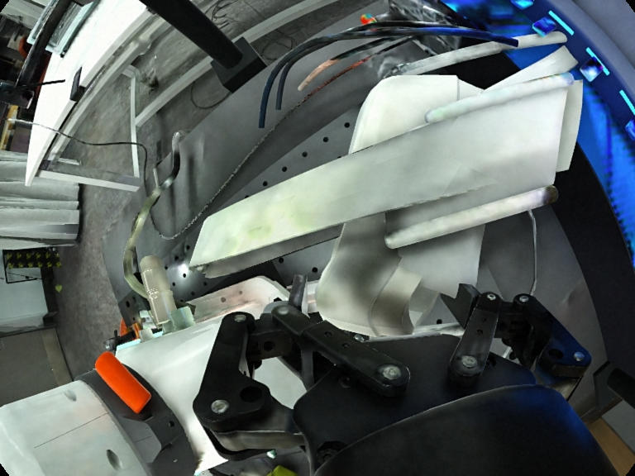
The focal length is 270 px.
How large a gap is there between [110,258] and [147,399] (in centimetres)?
37.0

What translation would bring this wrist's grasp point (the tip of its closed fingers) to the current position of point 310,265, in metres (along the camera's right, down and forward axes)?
(-0.043, 0.000, 0.084)

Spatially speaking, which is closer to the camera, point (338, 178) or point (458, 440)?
point (458, 440)

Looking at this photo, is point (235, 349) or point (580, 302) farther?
point (580, 302)

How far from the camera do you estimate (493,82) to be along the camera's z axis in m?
0.17

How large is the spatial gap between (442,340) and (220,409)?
82mm

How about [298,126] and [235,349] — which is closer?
[235,349]

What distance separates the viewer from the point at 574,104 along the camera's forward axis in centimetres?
10.4

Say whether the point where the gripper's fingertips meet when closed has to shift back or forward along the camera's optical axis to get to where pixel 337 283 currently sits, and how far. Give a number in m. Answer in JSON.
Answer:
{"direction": "back", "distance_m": 0.023}

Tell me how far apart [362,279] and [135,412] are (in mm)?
170

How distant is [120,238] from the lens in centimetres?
36.6

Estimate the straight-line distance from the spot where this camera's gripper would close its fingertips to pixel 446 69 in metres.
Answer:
0.23

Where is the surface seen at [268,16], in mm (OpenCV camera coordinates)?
(-277, -1244, 1133)

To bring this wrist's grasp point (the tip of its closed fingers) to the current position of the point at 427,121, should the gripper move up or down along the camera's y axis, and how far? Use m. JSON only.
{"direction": "up", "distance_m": 0.091}

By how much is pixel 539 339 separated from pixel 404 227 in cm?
8.8

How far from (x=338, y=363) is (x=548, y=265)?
252mm

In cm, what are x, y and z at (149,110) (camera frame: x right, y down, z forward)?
(-87.7, -66.6, 109.8)

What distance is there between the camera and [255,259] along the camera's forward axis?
182mm

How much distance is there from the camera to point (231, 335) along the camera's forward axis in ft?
0.31

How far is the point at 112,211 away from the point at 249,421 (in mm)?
2019

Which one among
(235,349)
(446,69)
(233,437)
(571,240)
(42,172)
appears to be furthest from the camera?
(42,172)

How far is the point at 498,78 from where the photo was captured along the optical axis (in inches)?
6.14

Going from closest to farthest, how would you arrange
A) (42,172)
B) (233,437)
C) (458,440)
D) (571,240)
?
(458,440) → (233,437) → (571,240) → (42,172)

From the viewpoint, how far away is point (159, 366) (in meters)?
0.15

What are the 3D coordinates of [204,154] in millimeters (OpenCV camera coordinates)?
(-143, -106, 309)

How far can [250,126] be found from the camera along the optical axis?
0.950 ft

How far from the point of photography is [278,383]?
171mm
